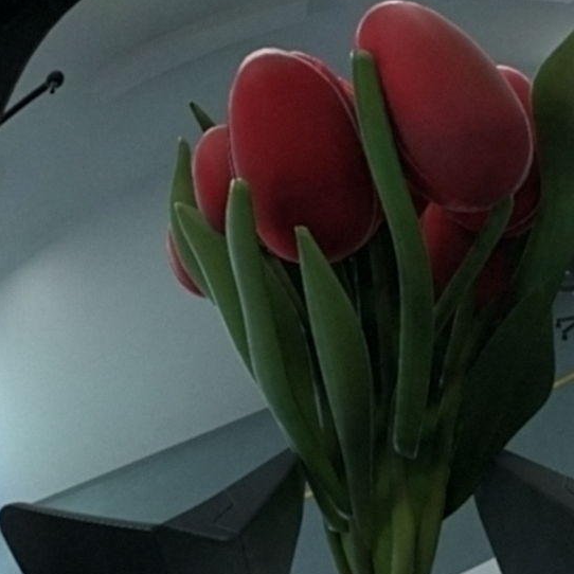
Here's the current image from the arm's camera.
The z-distance from the camera to the red flowers at pixel x=310, y=239 is 6.8 centimeters.
Depth-wise, of the spot at x=137, y=535 and the spot at x=497, y=461, the nearer is the spot at x=137, y=535.
The straight-line distance between the red flowers at pixel x=310, y=239 and the spot at x=321, y=325 is 1.5 centimeters.
Of the spot at x=368, y=336 and the spot at x=360, y=76, the camera is farther from the spot at x=368, y=336.
The distance between the lens and the spot at x=321, y=325 is 6.8 centimeters.
The spot at x=401, y=394 lies at roughly 7.6 centimeters from the camera.
From the viewpoint of this photo, the spot at x=474, y=189 is 5.9 centimeters away.
